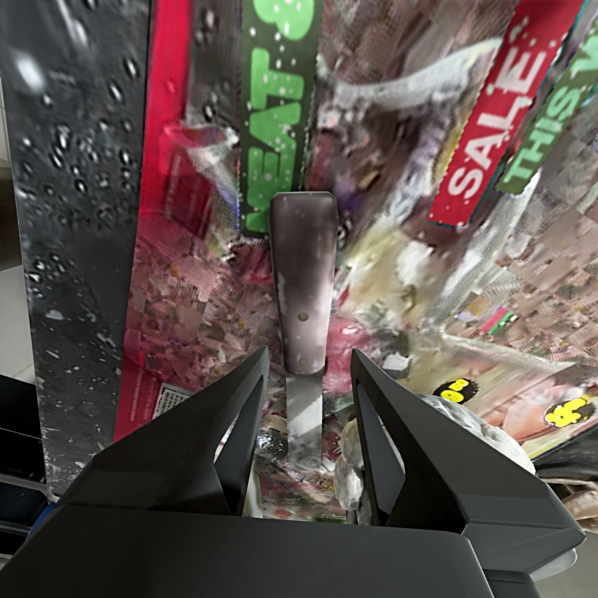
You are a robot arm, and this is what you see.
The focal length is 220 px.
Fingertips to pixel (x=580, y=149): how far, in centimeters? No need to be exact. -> The fingertips are 13 centimeters from pixel (x=580, y=149).
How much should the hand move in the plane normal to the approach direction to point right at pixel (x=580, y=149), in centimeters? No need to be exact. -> The gripper should go 9 centimeters right and 9 centimeters up.
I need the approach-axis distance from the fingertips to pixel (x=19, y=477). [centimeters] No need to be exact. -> Still 2 centimeters.
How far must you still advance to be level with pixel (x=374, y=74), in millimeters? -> 5 millimeters or so.
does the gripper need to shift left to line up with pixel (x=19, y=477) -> Yes
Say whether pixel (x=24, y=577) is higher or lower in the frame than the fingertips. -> Pixel (x=24, y=577) is lower in the frame.
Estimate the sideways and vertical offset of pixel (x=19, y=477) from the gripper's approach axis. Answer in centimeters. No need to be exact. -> The alignment correction needed for pixel (x=19, y=477) in the gripper's frame is 34 centimeters left and 23 centimeters down.
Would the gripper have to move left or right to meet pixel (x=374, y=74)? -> Right, no doubt.
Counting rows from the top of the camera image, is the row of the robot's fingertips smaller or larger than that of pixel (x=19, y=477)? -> The row number is smaller for the robot's fingertips.
